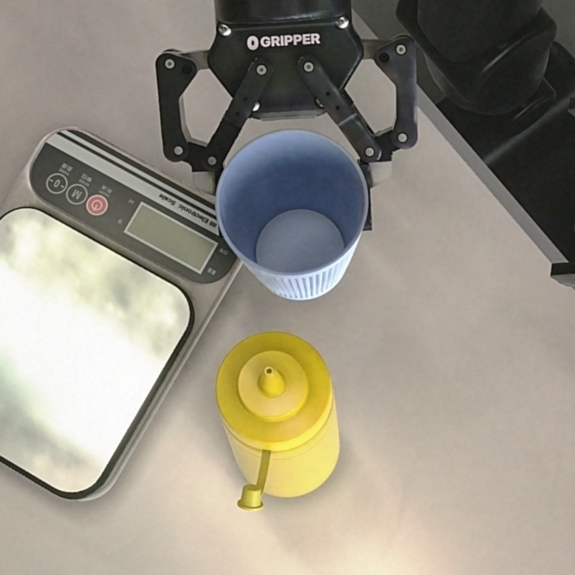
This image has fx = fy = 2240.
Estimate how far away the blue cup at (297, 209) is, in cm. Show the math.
Physical size ≈ 8.6 cm
Edges: (238, 150), (349, 261)
Size in pixels = √((349 − 238)² + (261 − 150)²) = 157 px
Distance = focal length × physical size / size in pixels = 2240 × 8.6 / 157 = 122.7 cm
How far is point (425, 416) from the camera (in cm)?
133.5
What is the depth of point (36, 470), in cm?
131.1
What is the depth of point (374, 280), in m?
1.357
